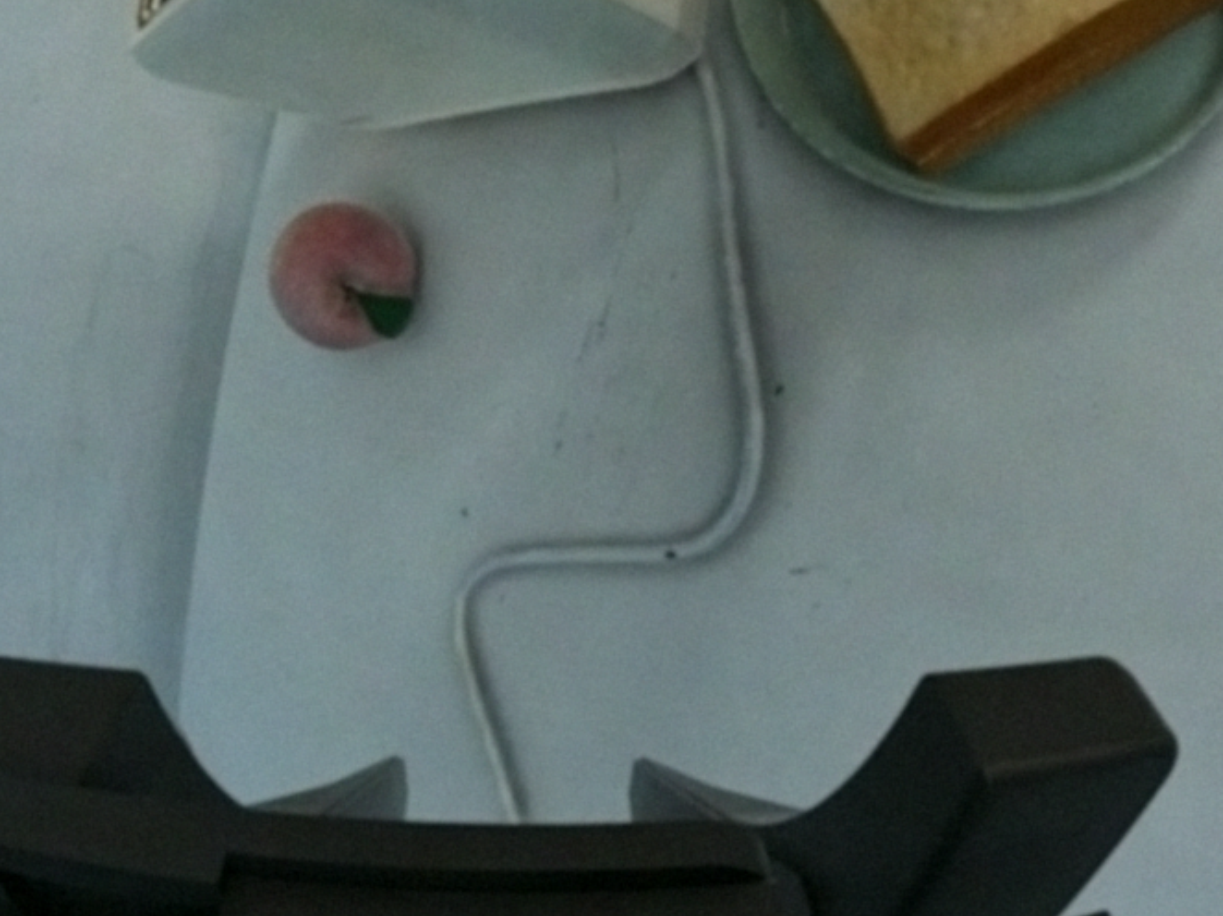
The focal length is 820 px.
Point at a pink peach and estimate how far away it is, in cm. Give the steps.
Pixel: (364, 274)
Opposite edges: (340, 201), (340, 350)
Size in the image = 350 - 201 = 149 px
Actual size ≈ 7.5 cm
Distance = focal length * actual size / size in the image = 820 * 7.5 / 149 = 41.3 cm
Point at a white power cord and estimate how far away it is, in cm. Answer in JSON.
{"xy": [739, 340], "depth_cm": 26.0}
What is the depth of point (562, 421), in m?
0.344
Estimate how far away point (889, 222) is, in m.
0.230
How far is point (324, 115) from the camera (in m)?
0.363
